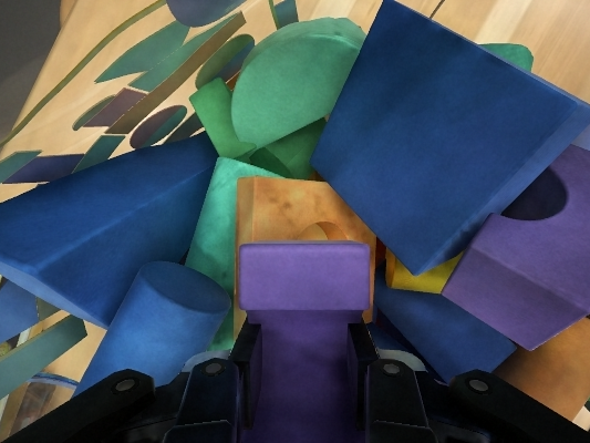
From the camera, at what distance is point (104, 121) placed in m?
0.124

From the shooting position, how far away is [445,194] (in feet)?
0.367

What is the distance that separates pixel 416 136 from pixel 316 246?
5.7 centimetres

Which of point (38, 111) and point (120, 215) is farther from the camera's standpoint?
point (120, 215)

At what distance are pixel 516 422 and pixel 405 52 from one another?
0.365 feet

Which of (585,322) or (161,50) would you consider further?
(585,322)

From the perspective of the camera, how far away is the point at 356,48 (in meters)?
0.129

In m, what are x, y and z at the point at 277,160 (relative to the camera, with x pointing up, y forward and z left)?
(0.030, 0.164, 0.009)

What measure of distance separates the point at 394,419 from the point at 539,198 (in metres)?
0.122

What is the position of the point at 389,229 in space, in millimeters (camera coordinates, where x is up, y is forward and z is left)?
(-3, 132, -38)

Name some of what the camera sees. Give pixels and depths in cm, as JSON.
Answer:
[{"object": "purple arch", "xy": [558, 219], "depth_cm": 11.4}, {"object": "green toy block", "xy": [308, 89], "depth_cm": 14.1}, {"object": "blue block", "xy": [392, 138], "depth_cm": 12.4}]

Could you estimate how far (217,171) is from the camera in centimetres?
15.9

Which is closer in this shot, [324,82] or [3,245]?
[3,245]

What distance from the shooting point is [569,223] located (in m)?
0.112

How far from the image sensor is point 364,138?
134 millimetres

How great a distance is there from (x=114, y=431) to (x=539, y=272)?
0.123m

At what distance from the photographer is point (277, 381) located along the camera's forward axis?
0.111 meters

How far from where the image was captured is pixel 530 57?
0.428 feet
